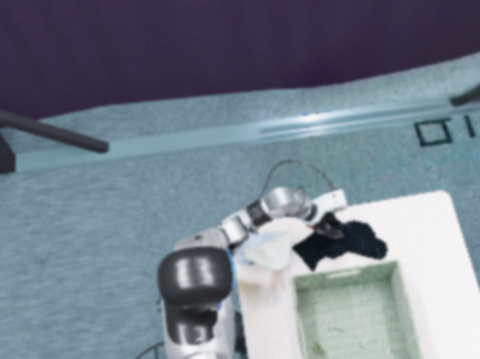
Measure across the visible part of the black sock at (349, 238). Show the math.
Actual size ≈ 14.5 cm
Edges: (320, 240), (376, 238)
Size in pixels = √((376 − 320)² + (240 − 238)²) = 56 px
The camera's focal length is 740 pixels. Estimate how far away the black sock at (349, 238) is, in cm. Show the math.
Distance = focal length × actual size ÷ size in pixels = 740 × 14.5 ÷ 56 = 191.6 cm
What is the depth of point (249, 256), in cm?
187.8
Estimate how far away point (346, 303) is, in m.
1.840
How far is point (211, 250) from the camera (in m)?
1.346
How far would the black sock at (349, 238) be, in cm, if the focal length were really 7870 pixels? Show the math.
Distance = focal length × actual size ÷ size in pixels = 7870 × 14.5 ÷ 56 = 2037.8 cm
